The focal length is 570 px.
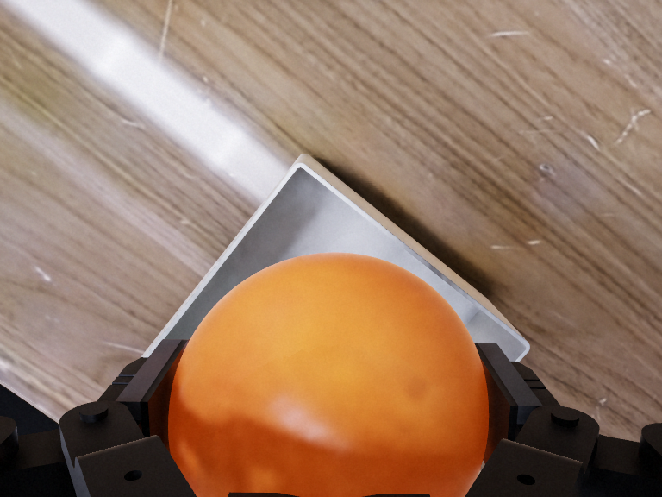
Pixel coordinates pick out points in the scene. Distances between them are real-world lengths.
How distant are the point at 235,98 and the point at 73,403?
0.173 meters

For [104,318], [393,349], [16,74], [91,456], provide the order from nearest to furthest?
[91,456] < [393,349] < [16,74] < [104,318]

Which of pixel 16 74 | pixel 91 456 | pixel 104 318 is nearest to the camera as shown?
pixel 91 456

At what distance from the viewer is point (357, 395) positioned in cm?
10.6

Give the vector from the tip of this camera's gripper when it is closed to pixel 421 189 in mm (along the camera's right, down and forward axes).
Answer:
(43, -61, 115)

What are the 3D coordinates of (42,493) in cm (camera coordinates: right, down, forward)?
(-5.1, 4.3, 10.0)

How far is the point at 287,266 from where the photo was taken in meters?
0.131

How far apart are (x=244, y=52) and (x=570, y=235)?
0.576 feet

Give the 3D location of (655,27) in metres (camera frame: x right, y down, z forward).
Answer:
(0.146, -0.099, 0.256)

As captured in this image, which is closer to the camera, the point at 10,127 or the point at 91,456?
the point at 91,456

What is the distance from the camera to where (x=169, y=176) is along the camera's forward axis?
265 mm

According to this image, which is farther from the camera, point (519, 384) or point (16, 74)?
point (16, 74)

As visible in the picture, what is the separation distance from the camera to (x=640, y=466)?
0.332ft

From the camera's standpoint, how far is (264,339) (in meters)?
0.113

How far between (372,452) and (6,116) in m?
0.238

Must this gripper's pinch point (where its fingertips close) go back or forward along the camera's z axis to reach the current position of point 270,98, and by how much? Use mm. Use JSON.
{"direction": "forward", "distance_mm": 105}

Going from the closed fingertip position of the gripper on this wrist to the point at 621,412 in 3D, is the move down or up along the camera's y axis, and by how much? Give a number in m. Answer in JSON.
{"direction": "down", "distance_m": 0.052}

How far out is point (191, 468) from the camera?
0.382 ft

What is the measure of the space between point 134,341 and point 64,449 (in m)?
0.189

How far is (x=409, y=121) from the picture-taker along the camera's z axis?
0.860ft

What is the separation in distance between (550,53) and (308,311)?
0.667 feet

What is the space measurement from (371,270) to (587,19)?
19.8 cm

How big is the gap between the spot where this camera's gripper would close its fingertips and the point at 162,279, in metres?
0.148

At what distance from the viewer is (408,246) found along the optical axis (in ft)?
0.702

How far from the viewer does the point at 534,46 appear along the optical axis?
256mm

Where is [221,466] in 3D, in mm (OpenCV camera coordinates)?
(-21, 42, 111)

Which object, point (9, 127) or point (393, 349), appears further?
point (9, 127)
